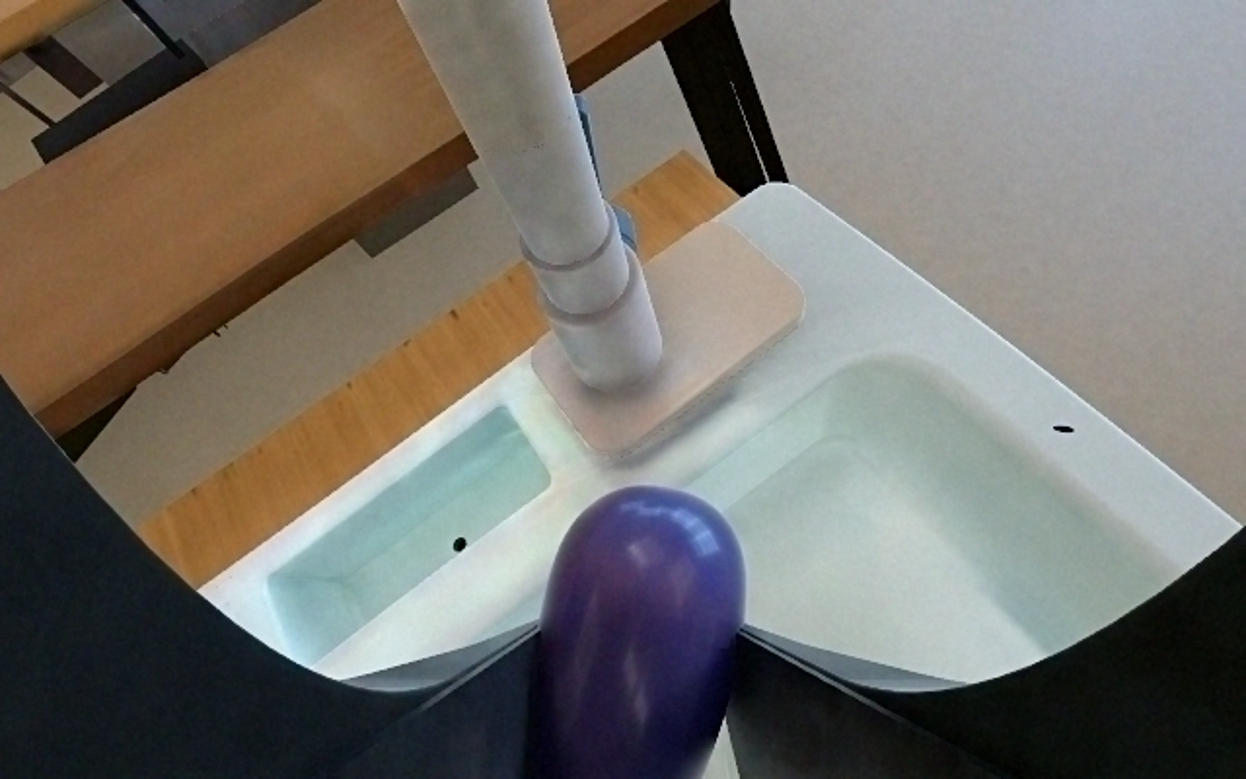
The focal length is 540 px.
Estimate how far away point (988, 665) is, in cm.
18.0
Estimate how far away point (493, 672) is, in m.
0.068
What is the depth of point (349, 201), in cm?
21.4
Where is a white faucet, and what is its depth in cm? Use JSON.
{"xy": [524, 69], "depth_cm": 7.7}
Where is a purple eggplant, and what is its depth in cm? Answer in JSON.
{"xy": [633, 647], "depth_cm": 8.7}
